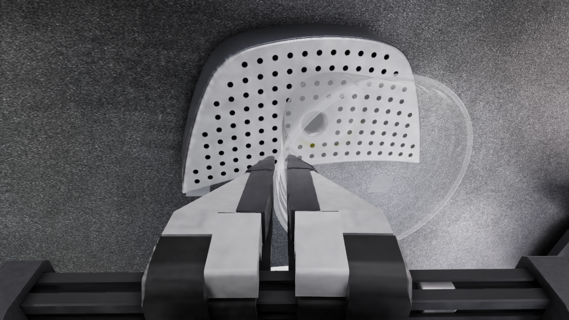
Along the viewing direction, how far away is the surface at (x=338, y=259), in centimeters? The depth is 7.7 cm.
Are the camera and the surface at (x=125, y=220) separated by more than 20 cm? Yes
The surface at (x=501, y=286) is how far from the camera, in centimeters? 8.9 cm.
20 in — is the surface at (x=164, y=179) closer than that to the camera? Yes
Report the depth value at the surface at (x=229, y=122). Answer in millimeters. It's roughly 215 mm from the lens.
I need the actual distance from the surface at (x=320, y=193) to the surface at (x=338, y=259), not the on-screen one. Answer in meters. It comes to 0.032 m.
